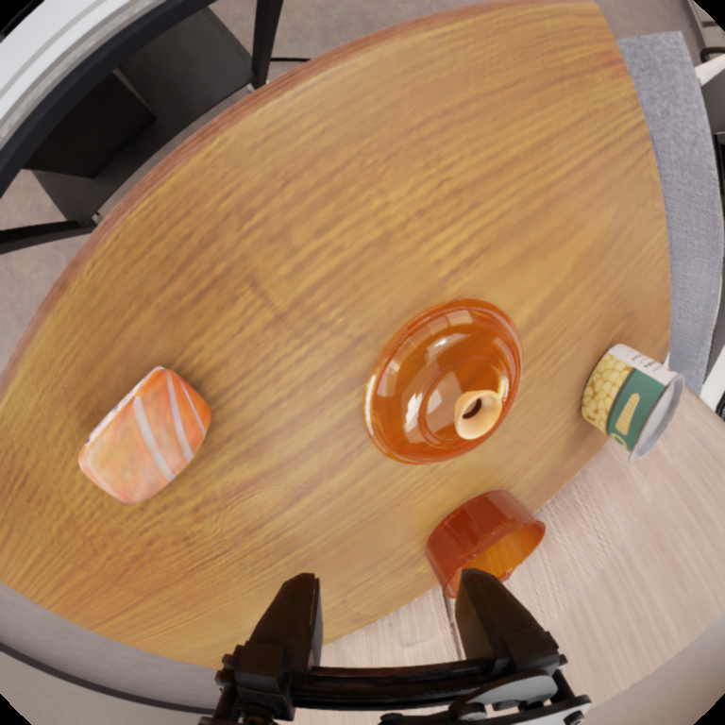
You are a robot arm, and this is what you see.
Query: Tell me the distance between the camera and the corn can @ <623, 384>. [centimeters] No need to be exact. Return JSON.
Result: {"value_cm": 17}
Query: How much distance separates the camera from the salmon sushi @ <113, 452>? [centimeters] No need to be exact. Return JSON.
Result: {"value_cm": 8}
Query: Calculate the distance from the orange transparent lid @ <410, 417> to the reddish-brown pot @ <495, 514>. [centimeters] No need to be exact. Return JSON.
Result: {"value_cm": 11}
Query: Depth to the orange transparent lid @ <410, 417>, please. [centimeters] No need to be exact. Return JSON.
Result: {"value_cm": 14}
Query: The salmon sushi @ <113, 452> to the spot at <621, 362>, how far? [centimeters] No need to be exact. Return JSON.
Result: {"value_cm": 27}
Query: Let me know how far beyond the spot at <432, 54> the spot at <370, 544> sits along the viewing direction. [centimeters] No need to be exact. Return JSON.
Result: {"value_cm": 10}
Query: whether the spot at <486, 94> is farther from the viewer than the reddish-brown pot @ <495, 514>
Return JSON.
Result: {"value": false}
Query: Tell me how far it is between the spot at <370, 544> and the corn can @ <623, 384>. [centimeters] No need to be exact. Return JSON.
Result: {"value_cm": 19}
